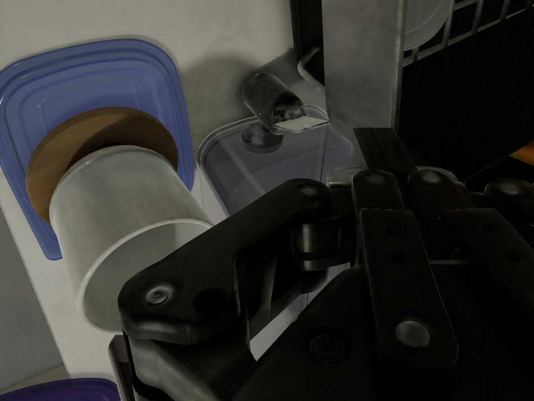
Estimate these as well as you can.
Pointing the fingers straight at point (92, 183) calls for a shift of 0.138 m left and 0.055 m down.
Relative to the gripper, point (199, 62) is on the left.
